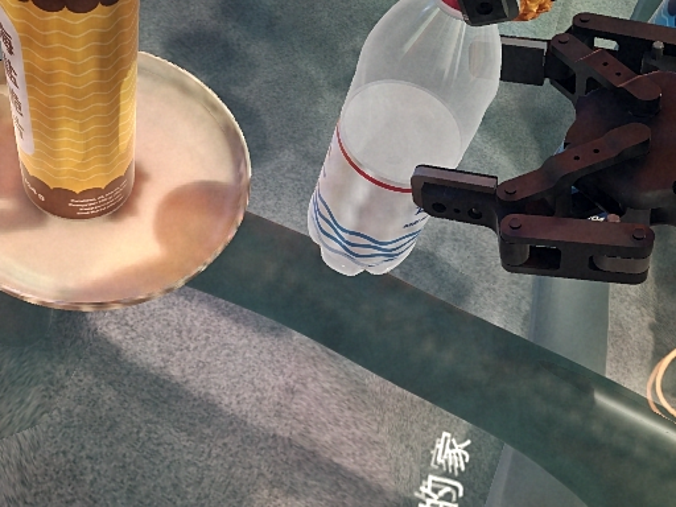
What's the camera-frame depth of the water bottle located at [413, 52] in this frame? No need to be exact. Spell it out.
fourteen inches
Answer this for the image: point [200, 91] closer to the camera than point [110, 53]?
nope
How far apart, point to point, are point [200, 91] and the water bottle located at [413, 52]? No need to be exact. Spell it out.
ten inches
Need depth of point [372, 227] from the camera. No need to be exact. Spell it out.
eighteen inches
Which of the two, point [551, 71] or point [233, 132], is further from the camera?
point [233, 132]
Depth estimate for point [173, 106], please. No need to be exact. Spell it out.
twenty-four inches
